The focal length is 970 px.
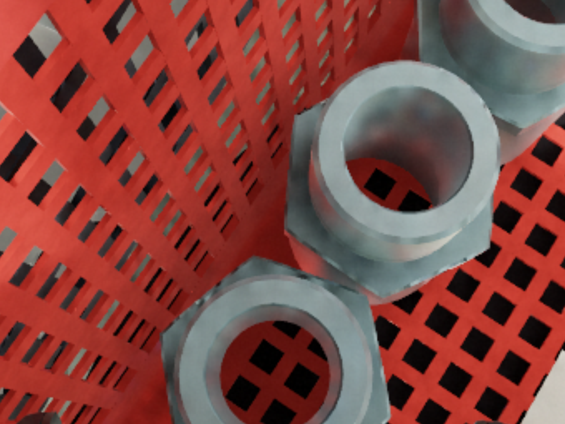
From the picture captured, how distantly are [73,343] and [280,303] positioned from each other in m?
0.03

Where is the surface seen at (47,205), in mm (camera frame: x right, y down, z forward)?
(-25, -1, 102)

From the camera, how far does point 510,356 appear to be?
0.629 ft

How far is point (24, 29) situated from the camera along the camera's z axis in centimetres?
8.0

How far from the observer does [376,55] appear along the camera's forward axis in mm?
191

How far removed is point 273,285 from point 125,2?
3.46 inches

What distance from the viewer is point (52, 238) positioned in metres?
0.11

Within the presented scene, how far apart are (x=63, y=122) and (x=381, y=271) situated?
0.208 ft

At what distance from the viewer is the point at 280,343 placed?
0.18 m

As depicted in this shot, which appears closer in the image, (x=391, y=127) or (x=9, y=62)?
(x=9, y=62)

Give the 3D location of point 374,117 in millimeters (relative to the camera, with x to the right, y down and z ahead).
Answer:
(13, -14, 141)

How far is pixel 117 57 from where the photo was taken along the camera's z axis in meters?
0.10

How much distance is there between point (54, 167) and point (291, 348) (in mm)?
102

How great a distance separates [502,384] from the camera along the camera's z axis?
0.18 meters

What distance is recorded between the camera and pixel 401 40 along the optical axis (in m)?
0.19

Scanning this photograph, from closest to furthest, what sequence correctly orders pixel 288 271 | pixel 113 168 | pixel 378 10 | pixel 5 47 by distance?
pixel 5 47
pixel 113 168
pixel 288 271
pixel 378 10

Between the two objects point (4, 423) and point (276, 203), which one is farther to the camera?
point (276, 203)
